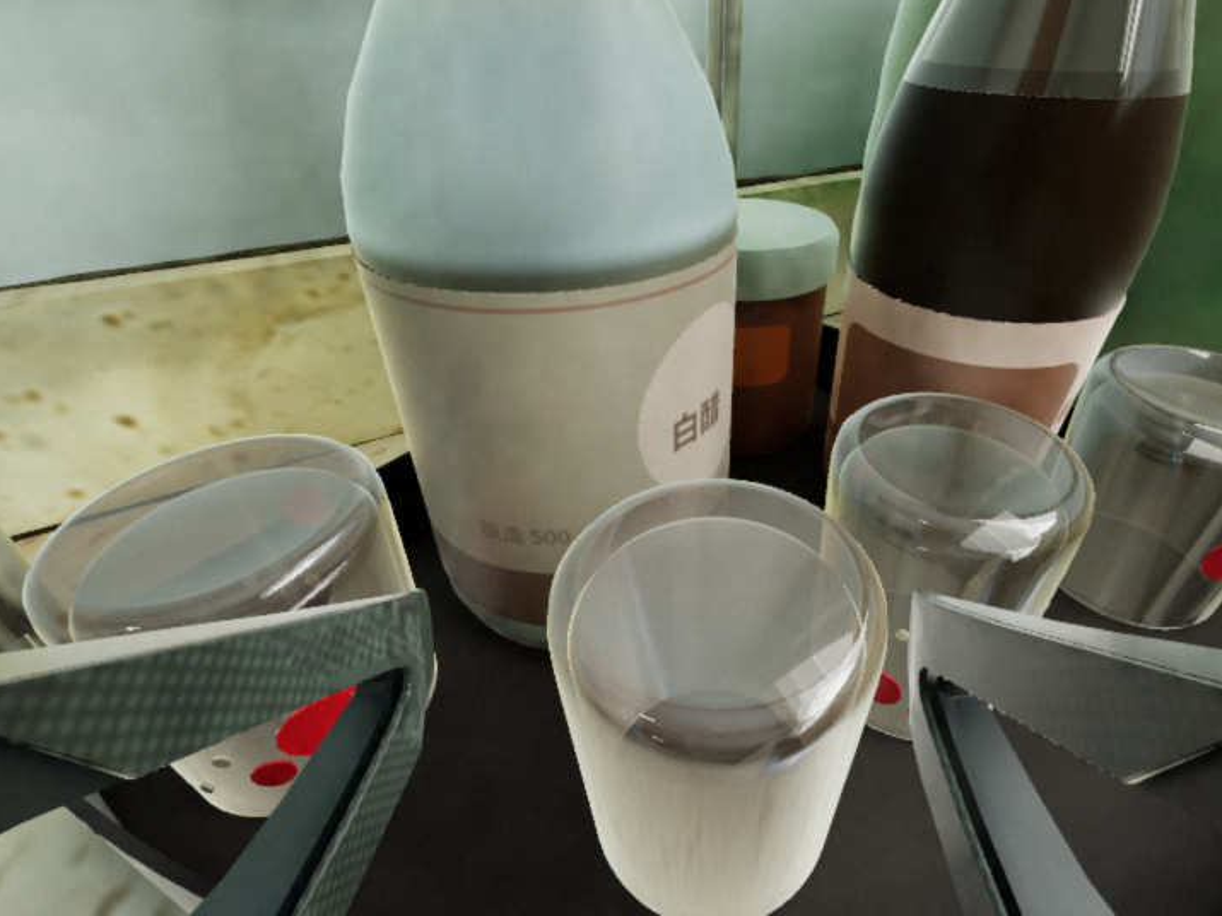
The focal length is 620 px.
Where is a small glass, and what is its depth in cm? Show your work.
Pixel: (682, 694)
Edges: (560, 697), (873, 697)
Apparent size = 873 − 560 = 313 px
True size ≈ 4.4 cm
Distance from the camera = focal length × true size / apparent size = 620 × 4.4 / 313 = 8.7 cm
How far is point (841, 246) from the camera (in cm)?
36.0
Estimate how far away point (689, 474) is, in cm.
14.7
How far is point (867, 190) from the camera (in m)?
0.143
